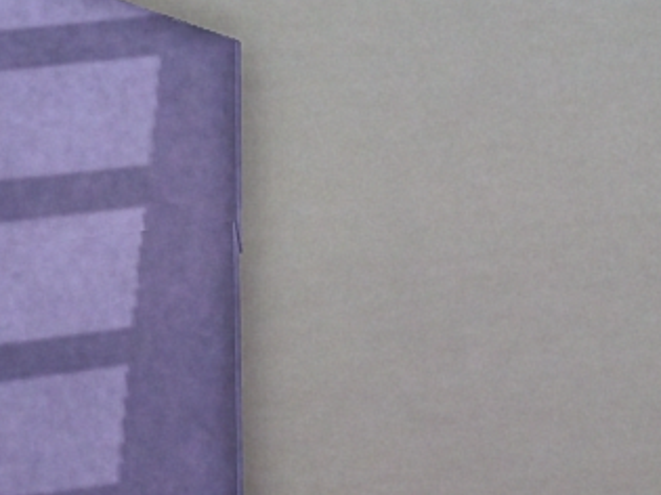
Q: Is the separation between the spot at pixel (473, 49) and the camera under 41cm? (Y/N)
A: Y.
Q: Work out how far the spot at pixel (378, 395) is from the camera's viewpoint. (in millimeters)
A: The camera is 192mm from the spot at pixel (378, 395).
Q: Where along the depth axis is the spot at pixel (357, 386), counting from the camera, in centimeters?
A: It's 19.1cm away.
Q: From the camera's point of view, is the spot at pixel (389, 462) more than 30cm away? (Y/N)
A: N.
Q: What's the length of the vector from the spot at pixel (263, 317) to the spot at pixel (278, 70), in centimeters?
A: Best guess: 4.5cm.
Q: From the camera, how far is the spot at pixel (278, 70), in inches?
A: It's roughly 7.8in from the lens.
